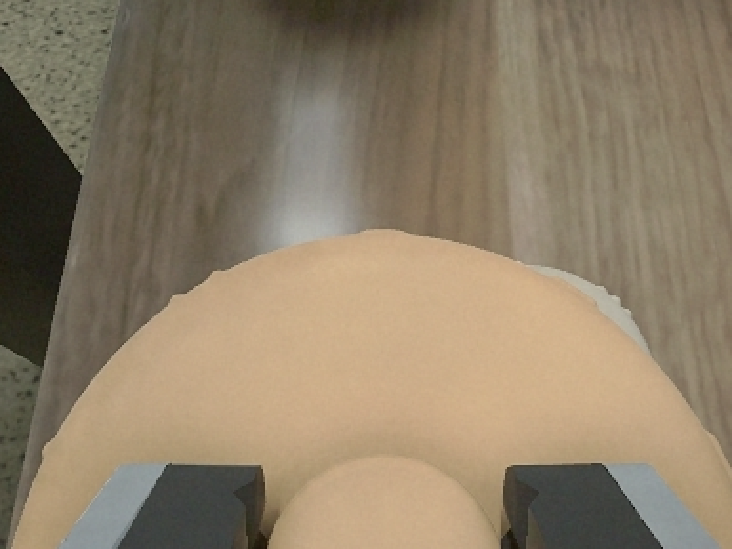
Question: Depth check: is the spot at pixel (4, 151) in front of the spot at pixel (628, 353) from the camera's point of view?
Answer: Nope.

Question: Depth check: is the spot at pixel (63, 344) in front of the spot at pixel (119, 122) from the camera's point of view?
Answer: Yep.

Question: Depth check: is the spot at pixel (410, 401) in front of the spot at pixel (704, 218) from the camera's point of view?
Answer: Yep.

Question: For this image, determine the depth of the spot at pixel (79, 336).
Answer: It's roughly 15.2 cm from the lens.

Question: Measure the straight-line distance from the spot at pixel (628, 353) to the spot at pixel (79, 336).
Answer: It comes to 11.9 cm.

